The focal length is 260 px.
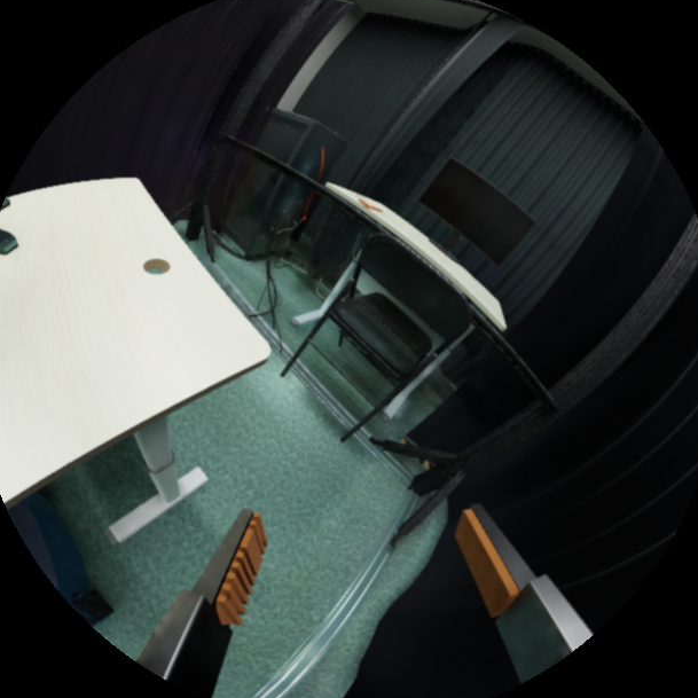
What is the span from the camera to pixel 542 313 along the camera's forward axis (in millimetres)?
818

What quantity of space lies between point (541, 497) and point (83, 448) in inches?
47.53

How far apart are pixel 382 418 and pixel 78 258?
137.5 centimetres

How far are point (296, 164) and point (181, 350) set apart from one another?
1.546 metres

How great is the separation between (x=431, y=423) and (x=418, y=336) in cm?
46.9

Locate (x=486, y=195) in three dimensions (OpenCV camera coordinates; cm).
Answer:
(66.6, -74.4, 97.6)

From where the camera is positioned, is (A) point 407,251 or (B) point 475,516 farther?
(A) point 407,251

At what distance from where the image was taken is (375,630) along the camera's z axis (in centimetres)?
53.6

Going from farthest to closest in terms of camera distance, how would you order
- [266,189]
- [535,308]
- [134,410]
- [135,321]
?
[266,189], [535,308], [135,321], [134,410]

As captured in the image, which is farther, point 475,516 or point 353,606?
point 353,606

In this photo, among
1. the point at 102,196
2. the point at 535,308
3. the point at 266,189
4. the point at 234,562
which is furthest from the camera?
the point at 266,189

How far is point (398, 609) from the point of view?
597mm

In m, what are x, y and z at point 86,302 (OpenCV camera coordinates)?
(-0.359, -0.066, 0.219)

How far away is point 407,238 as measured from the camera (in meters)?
0.831

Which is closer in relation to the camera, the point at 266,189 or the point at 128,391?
the point at 128,391

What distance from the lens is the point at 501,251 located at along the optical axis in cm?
104.0

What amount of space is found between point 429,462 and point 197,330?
1376mm

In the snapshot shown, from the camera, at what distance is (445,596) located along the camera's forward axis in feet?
1.808

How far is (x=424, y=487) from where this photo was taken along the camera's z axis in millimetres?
1055

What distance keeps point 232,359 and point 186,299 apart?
0.129 m

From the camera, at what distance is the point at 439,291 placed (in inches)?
28.36

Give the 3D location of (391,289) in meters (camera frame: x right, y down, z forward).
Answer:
(0.140, -0.197, 0.832)

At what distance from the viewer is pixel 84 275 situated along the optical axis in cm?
23.4
